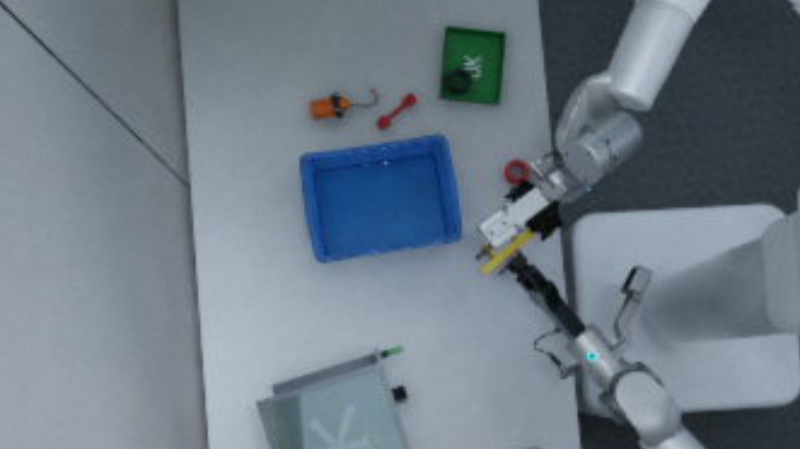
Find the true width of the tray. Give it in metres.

0.10 metres

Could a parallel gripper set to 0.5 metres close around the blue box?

yep

